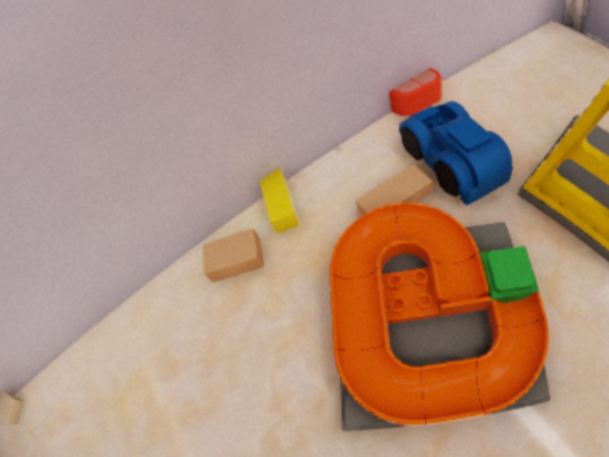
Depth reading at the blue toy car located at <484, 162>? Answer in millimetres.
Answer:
Around 238 millimeters.
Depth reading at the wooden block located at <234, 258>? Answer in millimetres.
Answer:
Around 268 millimeters.
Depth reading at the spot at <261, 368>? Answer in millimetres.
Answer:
Around 232 millimeters.
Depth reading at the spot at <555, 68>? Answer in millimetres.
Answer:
Around 329 millimeters.
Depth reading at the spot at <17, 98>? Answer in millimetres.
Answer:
Around 153 millimeters.
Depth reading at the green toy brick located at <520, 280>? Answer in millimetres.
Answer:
Around 185 millimeters.
